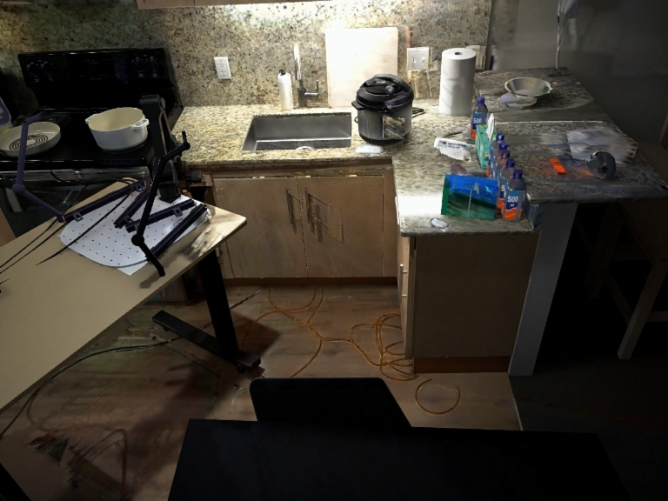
1. what is distance between the cream pan at [54, 136] and the white pot at [108, 131]
Roughly is fine.
They're about 0.4 m apart.
2. The spot at [520, 212] and the white pot at [108, 131]: how much farther off is the second one? Roughly is fine.
Something like 0.4 m.
3. how far away is the spot at [26, 110] from the camera in this shot
Roughly is fine.
Looks like 3.0 m.
4. From where this photo was taken, how far away is the cream pan at [54, 136]? Roughly is fine.
2.6 m from the camera.
